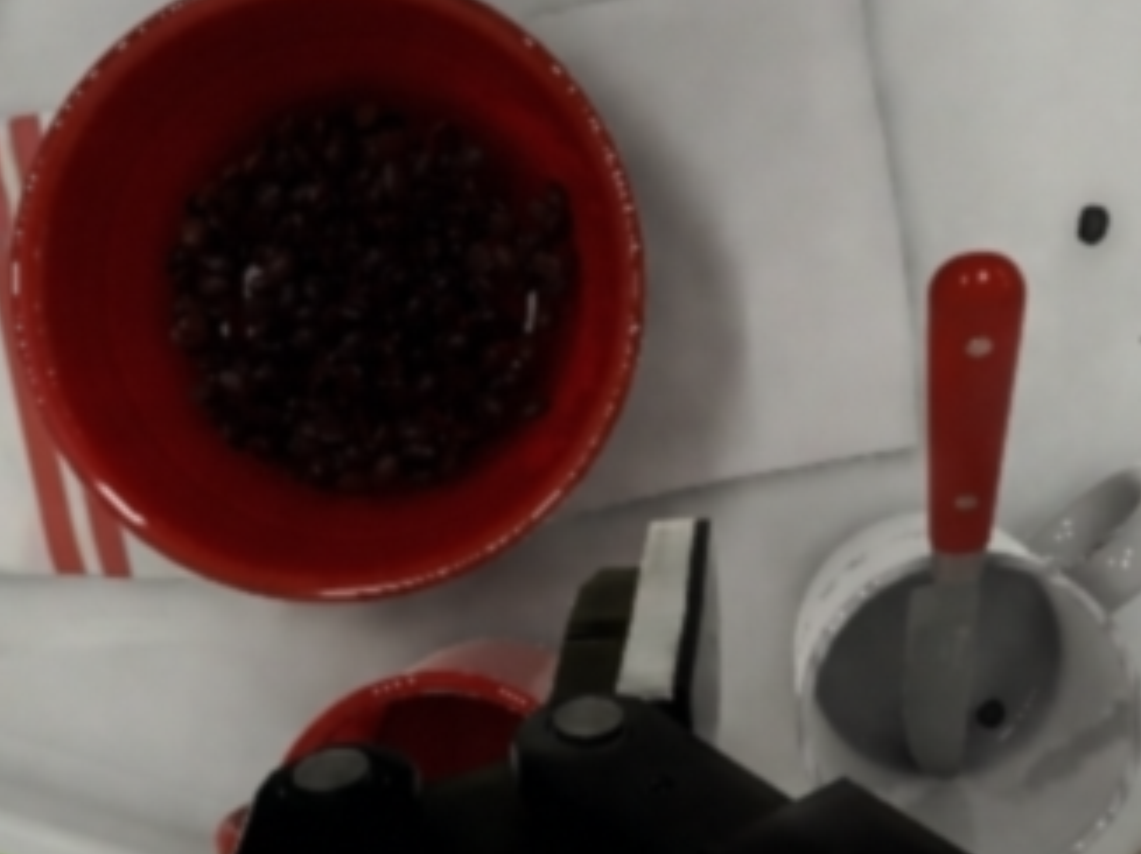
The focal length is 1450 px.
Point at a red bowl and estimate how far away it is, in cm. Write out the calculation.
Position in the image: (299, 61)
Endpoints: (11, 283), (647, 283)
Span in pixels = 647 − 11 = 636 px
Real span ≈ 16.5 cm
Distance = focal length × real span ÷ span in pixels = 1450 × 16.5 ÷ 636 = 37.6 cm
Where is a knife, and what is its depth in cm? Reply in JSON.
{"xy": [992, 348], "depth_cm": 26.2}
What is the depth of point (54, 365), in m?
0.378
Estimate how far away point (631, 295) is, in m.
0.369
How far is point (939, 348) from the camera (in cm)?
26.4
